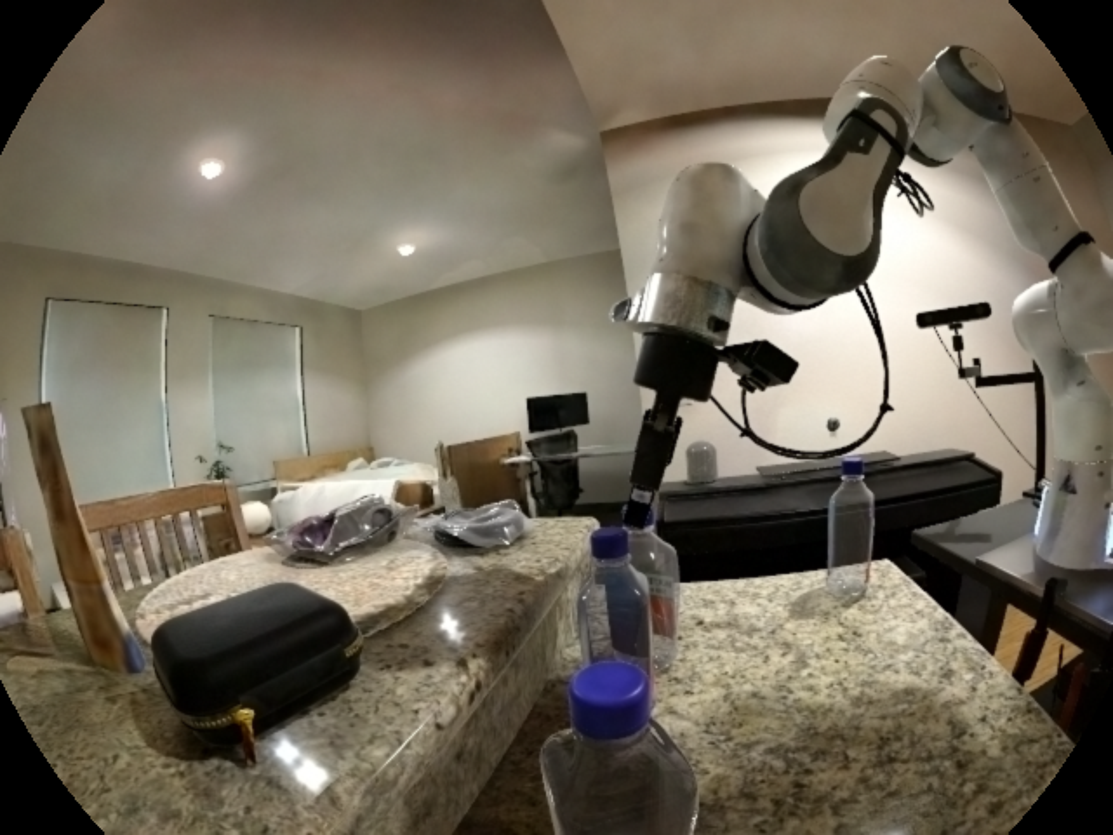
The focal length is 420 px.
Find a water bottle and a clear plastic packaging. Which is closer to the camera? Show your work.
Water bottle: pixel (849, 526), depth ≈ 42.3 cm
Clear plastic packaging: pixel (510, 519), depth ≈ 54.2 cm
Compare the depths: 42.3 < 54.2
Closer: water bottle
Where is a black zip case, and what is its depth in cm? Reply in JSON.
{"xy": [279, 634], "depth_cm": 17.9}
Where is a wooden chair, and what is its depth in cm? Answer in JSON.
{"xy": [162, 498], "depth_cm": 59.3}
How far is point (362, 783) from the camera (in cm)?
13.4
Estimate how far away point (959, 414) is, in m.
1.300
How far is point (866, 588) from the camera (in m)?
0.430
